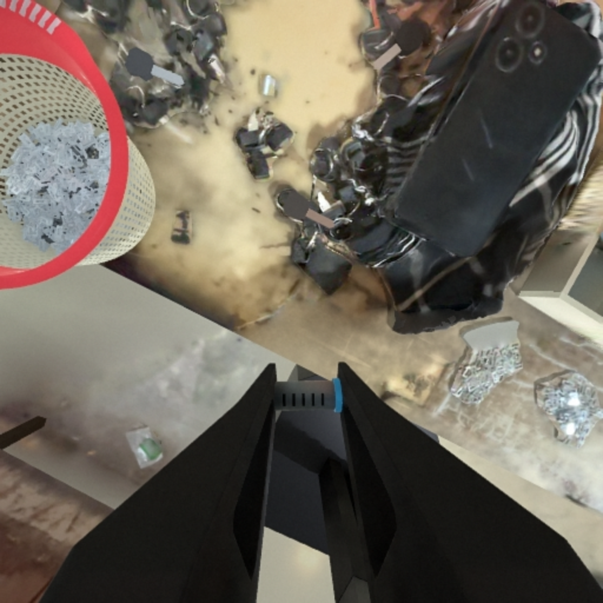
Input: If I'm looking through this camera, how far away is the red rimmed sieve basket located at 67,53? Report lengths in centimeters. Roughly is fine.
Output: Around 13 centimeters.
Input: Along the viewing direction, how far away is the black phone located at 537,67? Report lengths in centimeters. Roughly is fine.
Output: Around 16 centimeters.
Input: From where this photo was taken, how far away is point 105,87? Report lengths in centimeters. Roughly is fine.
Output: Around 13 centimeters.
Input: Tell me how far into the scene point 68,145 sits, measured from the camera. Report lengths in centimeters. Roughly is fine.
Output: Around 19 centimeters.
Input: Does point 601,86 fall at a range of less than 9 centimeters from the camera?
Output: No.
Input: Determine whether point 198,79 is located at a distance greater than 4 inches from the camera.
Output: Yes.
